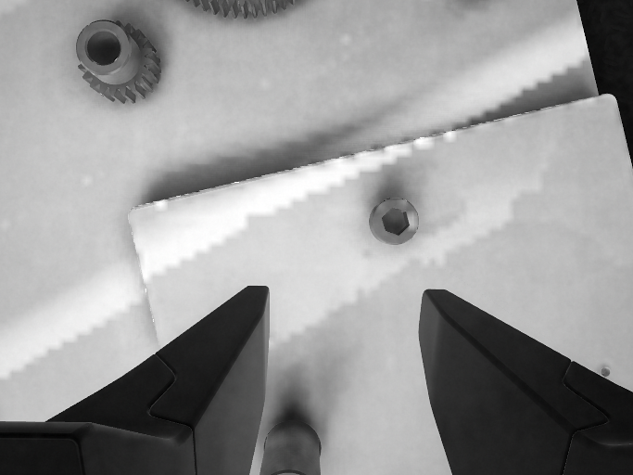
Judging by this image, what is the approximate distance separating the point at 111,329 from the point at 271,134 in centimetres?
8.1

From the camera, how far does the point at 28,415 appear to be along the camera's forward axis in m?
0.184

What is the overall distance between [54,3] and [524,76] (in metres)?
0.152

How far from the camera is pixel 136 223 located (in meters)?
0.171

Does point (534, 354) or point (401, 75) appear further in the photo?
point (401, 75)

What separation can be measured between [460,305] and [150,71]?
0.404 ft

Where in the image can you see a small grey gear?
(121, 72)

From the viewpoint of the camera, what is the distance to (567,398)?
0.065m

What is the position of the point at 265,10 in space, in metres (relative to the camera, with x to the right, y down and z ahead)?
(-0.016, -0.071, 0.181)

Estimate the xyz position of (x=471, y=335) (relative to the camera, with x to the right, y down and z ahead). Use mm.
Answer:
(22, 14, 84)

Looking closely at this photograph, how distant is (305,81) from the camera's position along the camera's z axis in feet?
0.610

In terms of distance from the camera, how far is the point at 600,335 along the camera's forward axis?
17.3 cm

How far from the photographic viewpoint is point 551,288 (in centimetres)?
17.3

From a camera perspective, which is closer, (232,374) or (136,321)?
(232,374)

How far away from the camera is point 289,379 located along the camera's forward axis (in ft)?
0.563

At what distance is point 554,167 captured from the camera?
0.569 feet

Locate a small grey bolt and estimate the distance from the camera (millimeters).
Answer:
(384, 226), 158 millimeters

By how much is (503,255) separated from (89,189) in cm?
13.0

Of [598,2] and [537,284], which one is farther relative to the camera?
[598,2]
